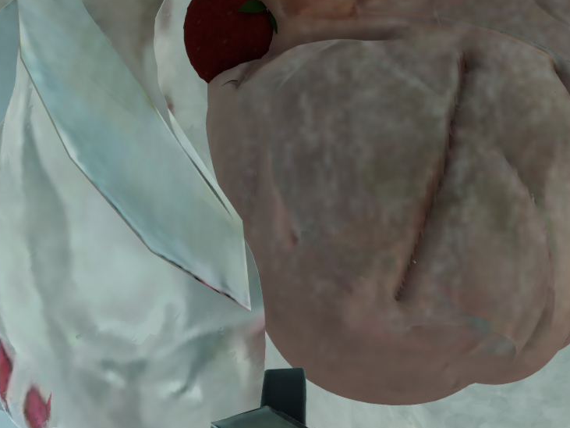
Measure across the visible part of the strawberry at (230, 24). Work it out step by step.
Physical size ≈ 3.4 cm
Edge pixels: (185, 47), (265, 8)
Apparent size = √((265 - 185)² + (47 - 8)²) = 89 px
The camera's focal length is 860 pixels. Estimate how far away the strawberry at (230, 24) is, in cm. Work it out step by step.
Distance from the camera = focal length · physical size / apparent size = 860 · 3.4 / 89 = 32.9 cm
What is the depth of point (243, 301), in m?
0.194
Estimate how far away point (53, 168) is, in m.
0.224
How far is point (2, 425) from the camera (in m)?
0.525
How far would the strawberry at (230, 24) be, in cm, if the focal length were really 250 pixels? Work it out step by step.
Distance from the camera = focal length · physical size / apparent size = 250 · 3.4 / 89 = 9.6 cm
